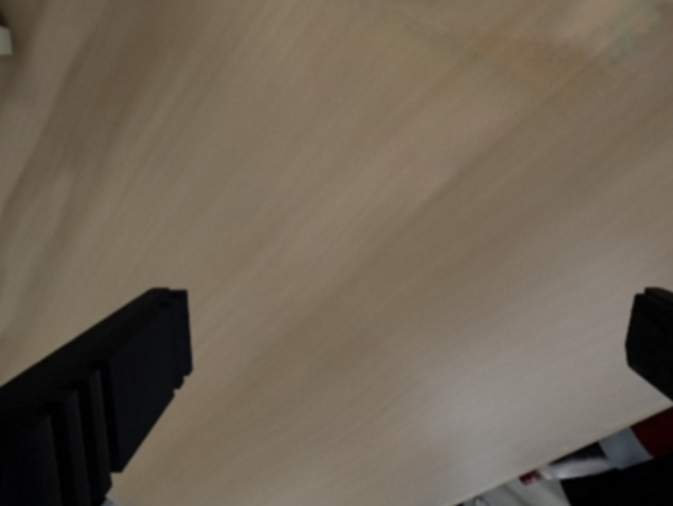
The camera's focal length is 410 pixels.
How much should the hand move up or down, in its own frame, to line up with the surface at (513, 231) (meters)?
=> Down 0.016 metres.
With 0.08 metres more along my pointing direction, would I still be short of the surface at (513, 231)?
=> Yes.
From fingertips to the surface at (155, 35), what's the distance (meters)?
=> 0.225 metres.
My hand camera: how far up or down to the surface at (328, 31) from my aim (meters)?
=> Up 0.089 metres.
